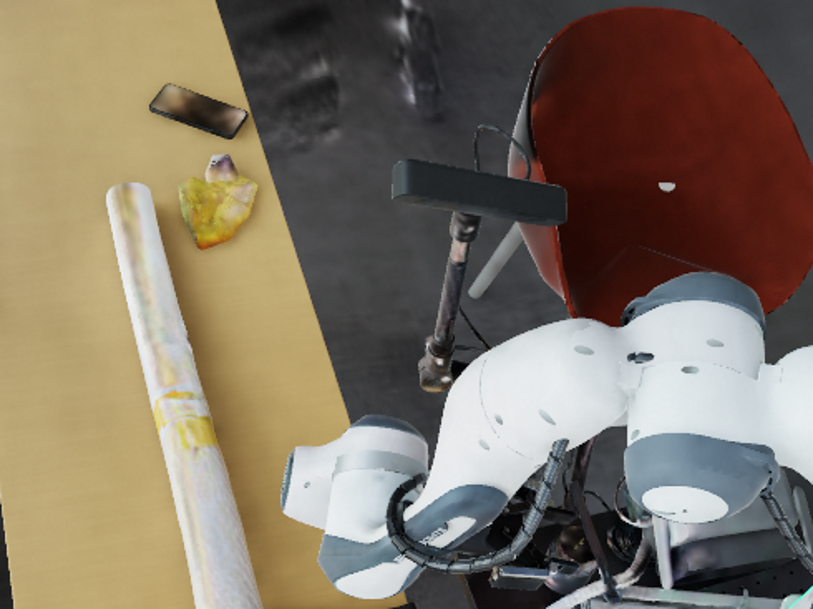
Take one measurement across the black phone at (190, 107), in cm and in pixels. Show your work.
Real span ≈ 15.1 cm
Edges: (156, 95), (242, 127)
Span in pixels = √((242 - 156)² + (127 - 95)²) = 92 px
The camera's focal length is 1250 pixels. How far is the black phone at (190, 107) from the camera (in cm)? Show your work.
Depth = focal length × real span / span in pixels = 1250 × 15.1 / 92 = 205.2 cm
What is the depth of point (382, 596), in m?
1.241
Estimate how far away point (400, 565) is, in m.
1.194
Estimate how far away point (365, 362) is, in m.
2.745
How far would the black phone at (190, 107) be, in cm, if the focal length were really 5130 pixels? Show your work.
Depth = focal length × real span / span in pixels = 5130 × 15.1 / 92 = 842.0 cm
